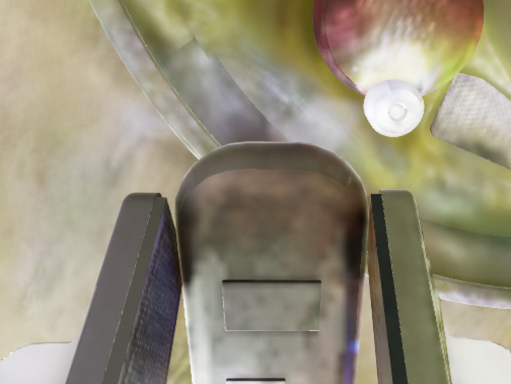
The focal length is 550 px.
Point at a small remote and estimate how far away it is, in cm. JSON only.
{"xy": [285, 216], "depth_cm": 9.6}
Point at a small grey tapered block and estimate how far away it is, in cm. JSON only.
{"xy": [503, 134], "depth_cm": 17.2}
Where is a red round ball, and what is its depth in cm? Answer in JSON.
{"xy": [407, 33], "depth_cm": 13.6}
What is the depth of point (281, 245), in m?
0.098
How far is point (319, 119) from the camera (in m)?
0.160
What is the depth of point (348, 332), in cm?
10.9
